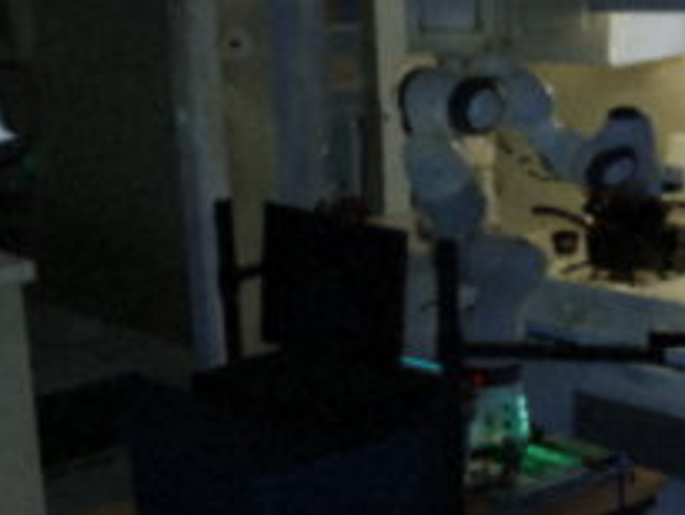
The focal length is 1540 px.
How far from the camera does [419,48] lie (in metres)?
4.387

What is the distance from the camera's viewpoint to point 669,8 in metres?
3.530

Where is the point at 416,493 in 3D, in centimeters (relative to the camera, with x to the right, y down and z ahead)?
(12.1, 39.0, 255.6)

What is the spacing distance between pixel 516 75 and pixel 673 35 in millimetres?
1386

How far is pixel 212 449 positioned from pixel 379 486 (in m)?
0.277

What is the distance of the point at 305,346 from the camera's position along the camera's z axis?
9.224 ft

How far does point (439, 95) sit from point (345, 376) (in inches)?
20.21

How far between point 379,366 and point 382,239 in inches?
8.74

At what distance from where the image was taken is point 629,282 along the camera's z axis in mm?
3599

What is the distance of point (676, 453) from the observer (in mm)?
3468

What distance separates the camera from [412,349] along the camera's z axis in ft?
13.703

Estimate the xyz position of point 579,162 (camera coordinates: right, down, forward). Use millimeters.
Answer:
(446, -179, 2960)

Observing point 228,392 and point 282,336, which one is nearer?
point 228,392

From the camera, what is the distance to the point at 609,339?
359.0 centimetres

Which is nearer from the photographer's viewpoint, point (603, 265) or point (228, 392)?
point (228, 392)

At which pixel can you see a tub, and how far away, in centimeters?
[289,503], 237.6 centimeters

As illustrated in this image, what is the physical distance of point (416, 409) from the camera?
2640 millimetres
